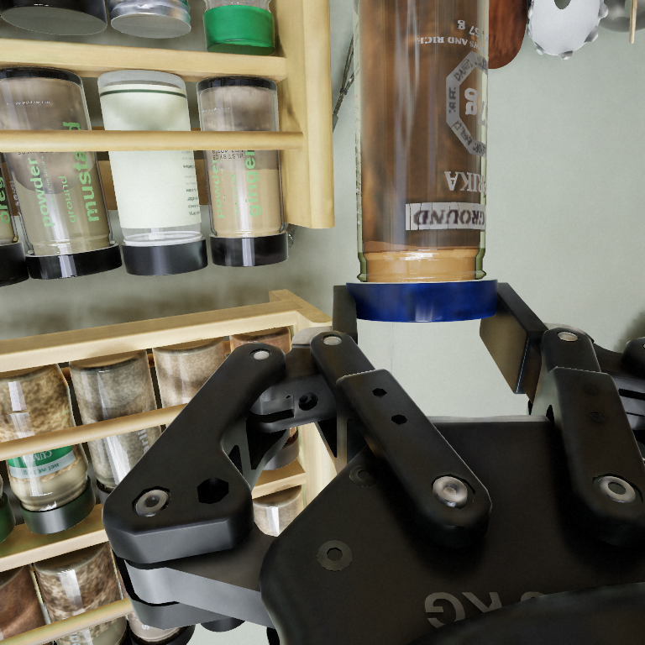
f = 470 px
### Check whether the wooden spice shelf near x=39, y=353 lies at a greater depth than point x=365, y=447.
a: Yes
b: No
a

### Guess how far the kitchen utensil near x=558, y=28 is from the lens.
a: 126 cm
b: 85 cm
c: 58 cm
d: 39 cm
d

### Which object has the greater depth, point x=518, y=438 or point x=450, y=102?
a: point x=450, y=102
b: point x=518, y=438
a

